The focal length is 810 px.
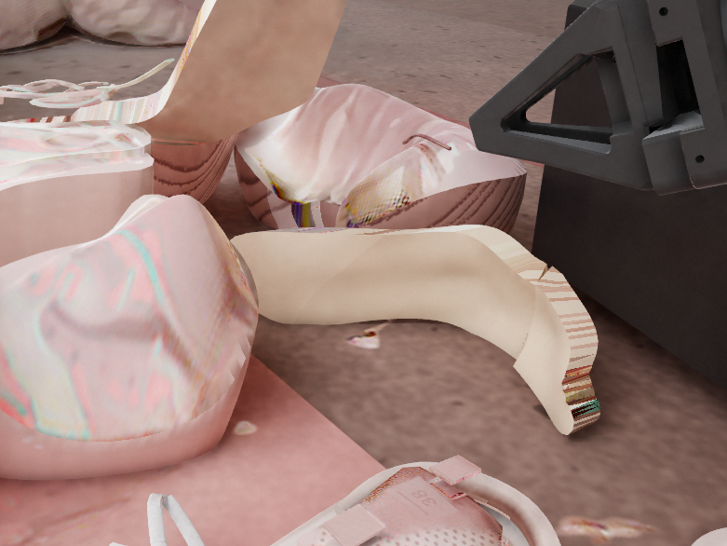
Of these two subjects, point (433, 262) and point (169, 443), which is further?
point (433, 262)

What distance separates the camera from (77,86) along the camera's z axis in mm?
604

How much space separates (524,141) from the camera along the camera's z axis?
31.7cm

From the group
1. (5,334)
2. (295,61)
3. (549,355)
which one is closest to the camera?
(5,334)

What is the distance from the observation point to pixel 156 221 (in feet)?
1.490

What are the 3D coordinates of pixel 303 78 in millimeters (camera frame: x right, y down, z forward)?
(-42, -137, 568)

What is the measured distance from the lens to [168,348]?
0.461 meters

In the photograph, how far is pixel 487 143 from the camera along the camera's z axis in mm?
329

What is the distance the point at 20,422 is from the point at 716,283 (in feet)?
1.410

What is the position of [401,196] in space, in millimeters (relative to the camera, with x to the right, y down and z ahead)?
(29, -60, 633)

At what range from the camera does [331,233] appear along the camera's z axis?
619mm

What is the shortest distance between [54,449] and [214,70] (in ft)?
0.838

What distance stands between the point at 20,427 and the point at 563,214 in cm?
42.9

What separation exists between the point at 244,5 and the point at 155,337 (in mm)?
199

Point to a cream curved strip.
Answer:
[390,268]

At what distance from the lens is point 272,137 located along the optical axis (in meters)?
0.798

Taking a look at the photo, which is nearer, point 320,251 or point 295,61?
point 295,61

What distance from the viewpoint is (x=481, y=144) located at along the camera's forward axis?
331 mm
